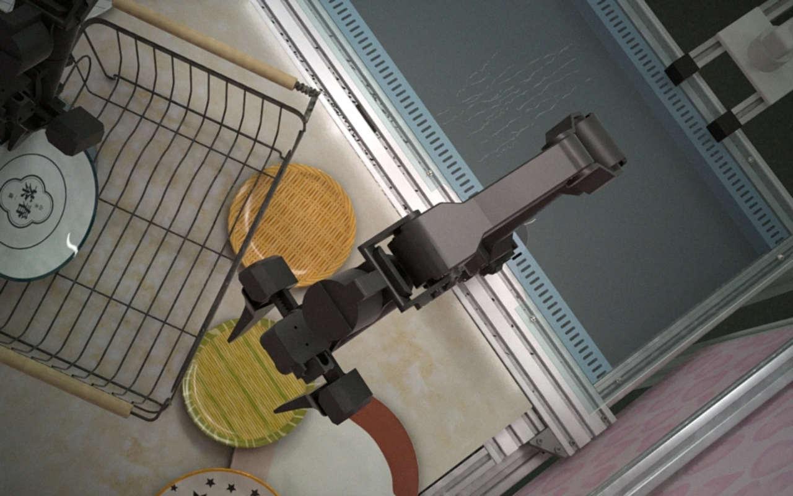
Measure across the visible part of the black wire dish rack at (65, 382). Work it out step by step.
Real span: about 46.3 cm
Edges: (49, 384), (211, 37)
Apparent span = sqrt((211 - 49)^2 + (384 - 37)^2) = 383 px
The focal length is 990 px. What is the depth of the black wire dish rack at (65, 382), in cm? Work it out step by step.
Depth = focal length * real span / apparent span = 990 * 46.3 / 383 = 119.7 cm
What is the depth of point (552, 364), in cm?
142.8
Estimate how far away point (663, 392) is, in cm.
142.5
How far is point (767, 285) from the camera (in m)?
1.51
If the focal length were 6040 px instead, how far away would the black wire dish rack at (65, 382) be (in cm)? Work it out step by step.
Depth = focal length * real span / apparent span = 6040 * 46.3 / 383 = 730.2 cm
